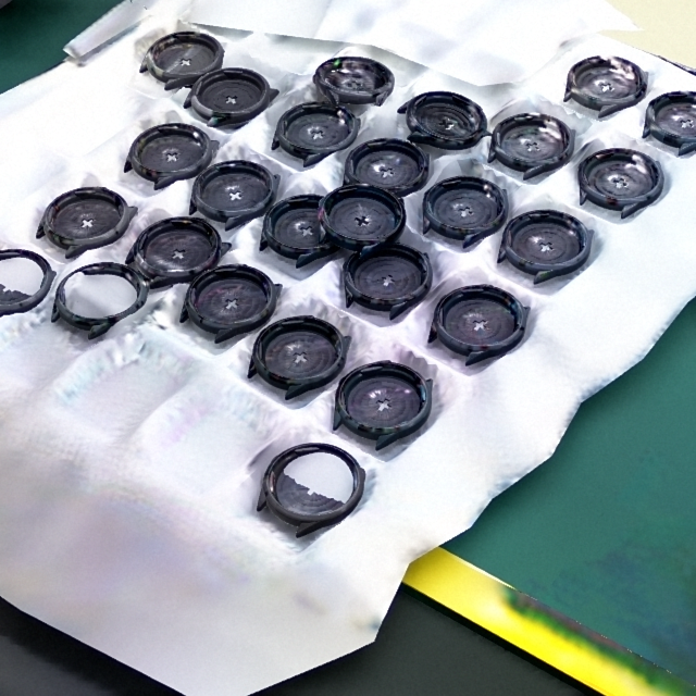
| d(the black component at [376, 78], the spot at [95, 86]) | 0.17 m |
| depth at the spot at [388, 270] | 0.83 m |
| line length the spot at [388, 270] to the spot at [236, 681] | 0.26 m |
